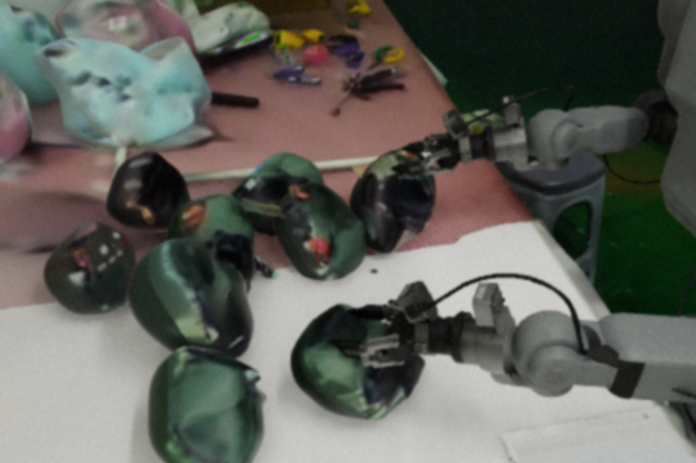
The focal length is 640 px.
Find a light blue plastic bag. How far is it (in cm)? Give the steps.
Pixel: (127, 91)
Edge pixels: (57, 93), (210, 93)
Apparent span = 210 - 57 = 153 px
Actual span ≈ 35.5 cm
Depth = focal length · actual span / apparent span = 640 · 35.5 / 153 = 148.5 cm
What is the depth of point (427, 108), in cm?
171.9
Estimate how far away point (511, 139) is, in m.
1.176
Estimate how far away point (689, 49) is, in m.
1.004
